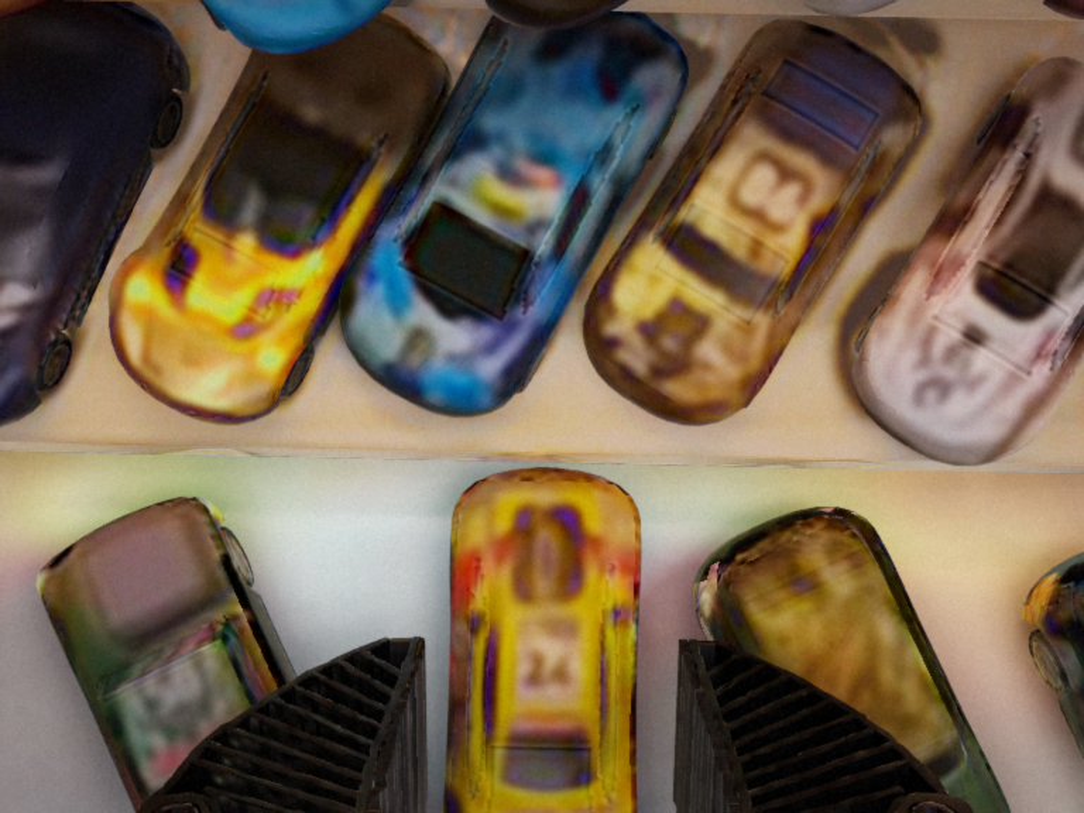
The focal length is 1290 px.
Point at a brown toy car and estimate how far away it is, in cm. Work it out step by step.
Pixel: (716, 290)
Opposite edges: (635, 404), (860, 43)
Apparent size = √((860 − 635)² + (404 − 43)²) = 425 px
True size ≈ 6.5 cm
Distance = focal length × true size / apparent size = 1290 × 6.5 / 425 = 19.7 cm
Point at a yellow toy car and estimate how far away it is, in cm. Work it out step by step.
Pixel: (520, 692)
Opposite edges: (450, 639), (637, 642)
Apparent size = √((637 − 450)² + (642 − 639)²) = 187 px
True size ≈ 2.9 cm
Distance = focal length × true size / apparent size = 1290 × 2.9 / 187 = 20.0 cm
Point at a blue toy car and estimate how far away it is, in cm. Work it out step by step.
Pixel: (534, 174)
Opposite edges: (420, 148), (599, 248)
Apparent size = √((599 − 420)² + (248 − 148)²) = 205 px
True size ≈ 3.2 cm
Distance = focal length × true size / apparent size = 1290 × 3.2 / 205 = 20.1 cm
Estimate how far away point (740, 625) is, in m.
0.195
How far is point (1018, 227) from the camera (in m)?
0.188
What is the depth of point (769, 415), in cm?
20.4
